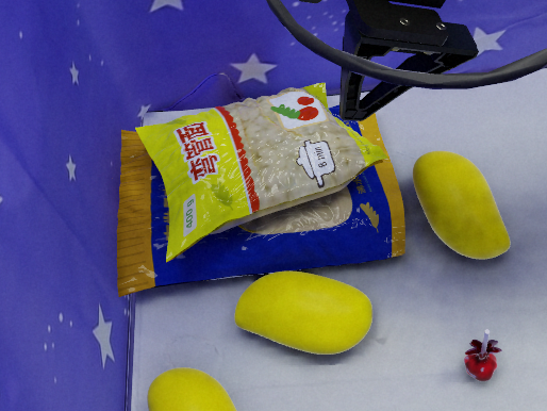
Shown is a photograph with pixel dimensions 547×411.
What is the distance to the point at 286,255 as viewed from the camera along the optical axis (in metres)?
0.721

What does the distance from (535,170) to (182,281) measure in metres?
0.346

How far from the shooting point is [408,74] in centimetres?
29.8

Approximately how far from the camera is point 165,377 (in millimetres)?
652

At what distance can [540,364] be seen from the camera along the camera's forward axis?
66.4 centimetres

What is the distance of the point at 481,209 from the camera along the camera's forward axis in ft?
2.275

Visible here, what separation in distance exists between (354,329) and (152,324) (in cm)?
18.8

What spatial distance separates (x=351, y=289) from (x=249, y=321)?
0.292ft

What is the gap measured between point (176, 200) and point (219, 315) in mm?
112

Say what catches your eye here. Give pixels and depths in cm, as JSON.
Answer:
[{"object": "food bag", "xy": [268, 148], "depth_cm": 71.0}]

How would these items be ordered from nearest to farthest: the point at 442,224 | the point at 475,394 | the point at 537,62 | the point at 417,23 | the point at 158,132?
the point at 537,62, the point at 417,23, the point at 475,394, the point at 442,224, the point at 158,132

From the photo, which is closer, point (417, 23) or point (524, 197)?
point (417, 23)

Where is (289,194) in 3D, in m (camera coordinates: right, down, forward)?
(0.014, -0.010, 0.693)

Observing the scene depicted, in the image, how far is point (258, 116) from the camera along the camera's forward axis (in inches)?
28.96

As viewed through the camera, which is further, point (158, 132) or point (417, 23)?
point (158, 132)

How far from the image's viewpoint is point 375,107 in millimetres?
446

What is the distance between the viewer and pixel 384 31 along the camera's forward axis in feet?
1.215

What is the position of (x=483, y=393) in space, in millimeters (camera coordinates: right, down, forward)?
(169, 150, 658)
